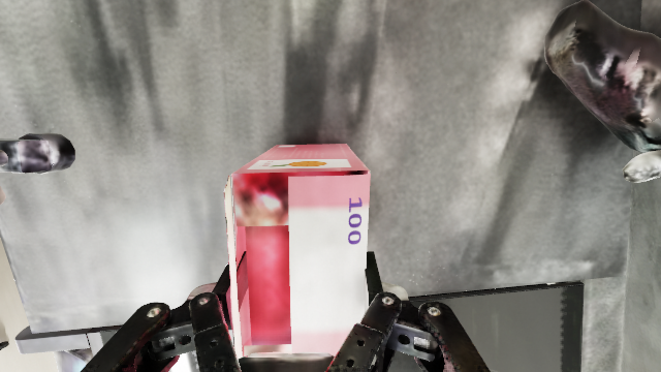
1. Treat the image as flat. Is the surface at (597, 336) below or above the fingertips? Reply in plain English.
In the image, the surface at (597, 336) is below the fingertips.
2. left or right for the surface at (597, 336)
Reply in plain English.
To line up with the surface at (597, 336), the gripper must shift right.
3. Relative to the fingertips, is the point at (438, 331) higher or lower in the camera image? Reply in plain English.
The point at (438, 331) is lower in the camera image.
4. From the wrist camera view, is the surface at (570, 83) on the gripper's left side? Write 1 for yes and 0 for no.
0
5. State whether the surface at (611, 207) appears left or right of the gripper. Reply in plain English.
For alignment with the surface at (611, 207), the direction of travel is right.
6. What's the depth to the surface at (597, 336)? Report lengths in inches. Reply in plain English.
The picture puts the surface at (597, 336) at a depth of 13.2 inches.
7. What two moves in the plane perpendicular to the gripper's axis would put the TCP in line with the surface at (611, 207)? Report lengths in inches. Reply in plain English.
In the gripper's frame, pointing the fingers straight at the surface at (611, 207) calls for a shift of 11.5 inches to the right and 0.9 inches down.
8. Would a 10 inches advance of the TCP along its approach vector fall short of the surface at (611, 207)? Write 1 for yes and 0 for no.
0
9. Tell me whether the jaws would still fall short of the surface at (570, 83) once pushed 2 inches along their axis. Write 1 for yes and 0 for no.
1
